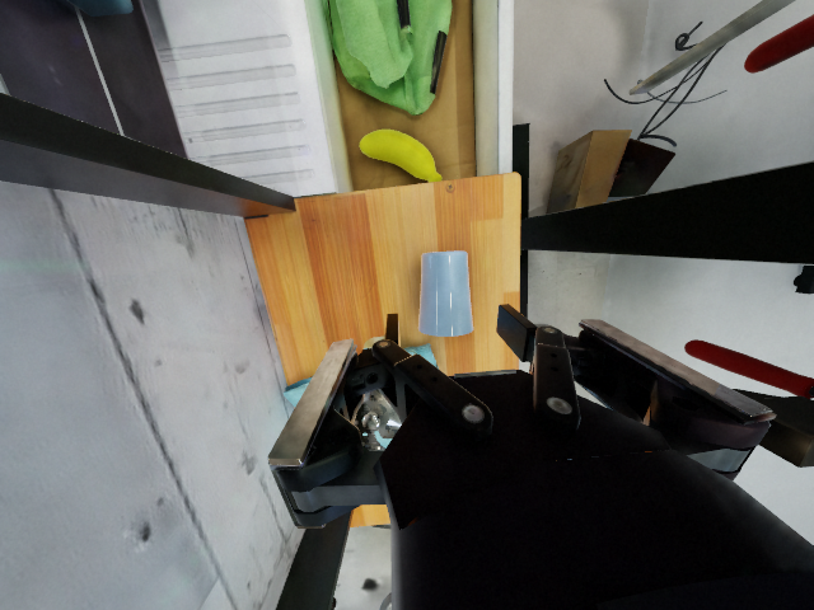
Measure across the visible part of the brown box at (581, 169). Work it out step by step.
Physical size ≈ 16.5 cm
Endpoints: (557, 160), (614, 181)
Size in pixels = √((614 − 557)² + (181 − 160)²) = 61 px
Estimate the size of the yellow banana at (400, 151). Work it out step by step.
Physical size ≈ 8.0 cm
Endpoints: (365, 136), (434, 166)
Size in pixels = √((434 − 365)² + (166 − 136)²) = 75 px
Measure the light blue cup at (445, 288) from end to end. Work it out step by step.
Physical size ≈ 6.7 cm
Endpoints: (445, 251), (445, 336)
Size in pixels = 336 − 251 = 85 px
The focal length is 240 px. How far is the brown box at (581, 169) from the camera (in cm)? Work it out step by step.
Distance = focal length × physical size ÷ size in pixels = 240 × 16.5 ÷ 61 = 64.9 cm
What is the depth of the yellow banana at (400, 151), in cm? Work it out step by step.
Distance = focal length × physical size ÷ size in pixels = 240 × 8.0 ÷ 75 = 25.6 cm
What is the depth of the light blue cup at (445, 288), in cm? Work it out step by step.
Distance = focal length × physical size ÷ size in pixels = 240 × 6.7 ÷ 85 = 18.9 cm
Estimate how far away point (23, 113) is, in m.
0.065
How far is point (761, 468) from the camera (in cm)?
104.0
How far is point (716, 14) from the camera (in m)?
0.631
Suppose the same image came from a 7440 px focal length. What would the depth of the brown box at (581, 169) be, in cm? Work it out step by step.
Distance = focal length × physical size ÷ size in pixels = 7440 × 16.5 ÷ 61 = 2012.5 cm
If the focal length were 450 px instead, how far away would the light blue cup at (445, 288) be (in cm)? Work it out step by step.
Distance = focal length × physical size ÷ size in pixels = 450 × 6.7 ÷ 85 = 35.5 cm
